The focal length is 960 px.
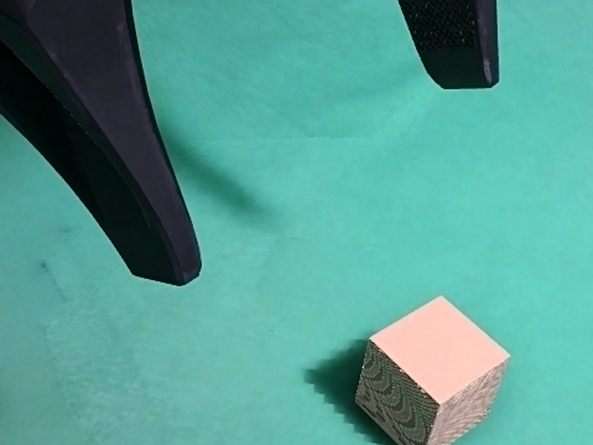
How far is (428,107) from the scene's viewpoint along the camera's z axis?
42.3cm

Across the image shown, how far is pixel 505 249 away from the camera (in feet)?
1.177

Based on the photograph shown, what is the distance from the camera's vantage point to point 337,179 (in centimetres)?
38.0

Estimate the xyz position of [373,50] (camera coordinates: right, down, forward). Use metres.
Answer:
(0.037, -0.082, 0.456)

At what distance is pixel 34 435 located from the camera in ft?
0.911

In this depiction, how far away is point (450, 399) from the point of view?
0.266 meters

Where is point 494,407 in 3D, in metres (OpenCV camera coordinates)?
(0.063, 0.059, 0.302)

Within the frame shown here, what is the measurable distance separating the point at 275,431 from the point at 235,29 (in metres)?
0.228

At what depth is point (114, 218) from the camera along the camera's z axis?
8.25 inches

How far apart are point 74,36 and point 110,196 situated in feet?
0.145

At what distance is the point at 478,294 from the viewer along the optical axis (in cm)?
34.0

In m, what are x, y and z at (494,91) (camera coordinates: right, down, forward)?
(0.093, -0.061, 0.440)

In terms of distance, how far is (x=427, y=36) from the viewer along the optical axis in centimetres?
26.7

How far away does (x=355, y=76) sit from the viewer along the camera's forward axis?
0.436 m
